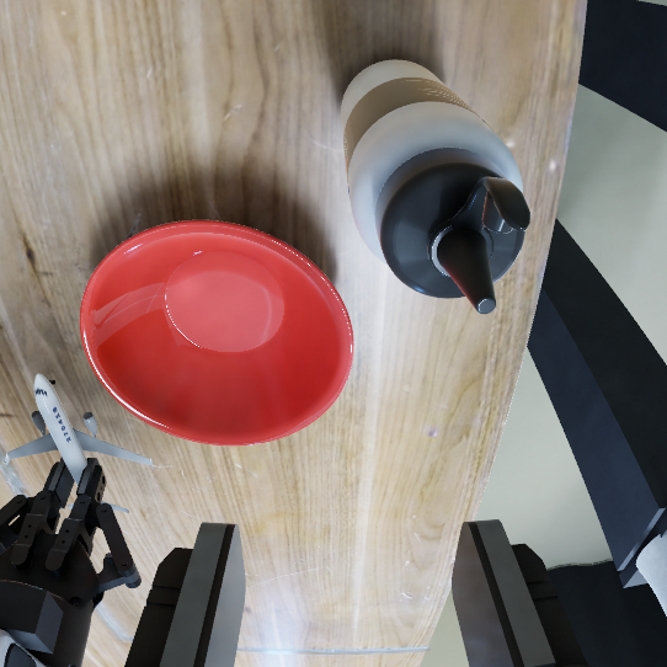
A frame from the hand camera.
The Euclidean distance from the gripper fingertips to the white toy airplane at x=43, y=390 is two hundred ninety-seven millimetres.
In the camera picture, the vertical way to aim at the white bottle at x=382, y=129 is up.
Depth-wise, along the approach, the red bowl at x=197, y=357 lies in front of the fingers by two hundred sixty-eight millimetres.
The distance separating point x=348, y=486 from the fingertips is three hundred ninety-four millimetres.
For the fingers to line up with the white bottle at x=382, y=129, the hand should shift fourteen millimetres right.
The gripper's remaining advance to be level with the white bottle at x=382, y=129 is one hundred thirteen millimetres.
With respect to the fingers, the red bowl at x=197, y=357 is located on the left.
